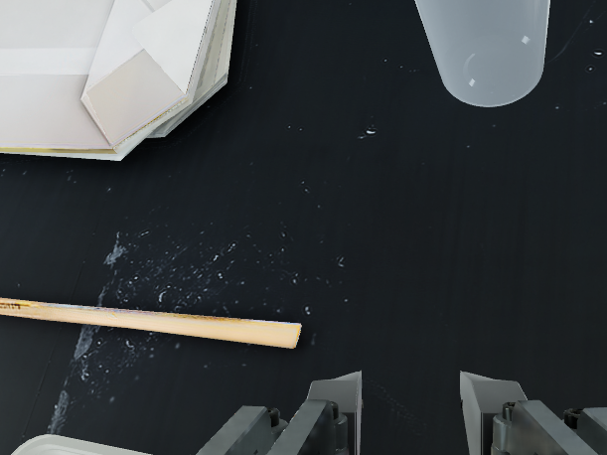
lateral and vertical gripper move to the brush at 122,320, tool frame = left 147 millimetres, then down 14 millimetres
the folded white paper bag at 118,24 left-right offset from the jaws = left 181 millimetres
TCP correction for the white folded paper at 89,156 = left 185 millimetres, then up 74 millimetres
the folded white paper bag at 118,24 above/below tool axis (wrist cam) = up 162 millimetres
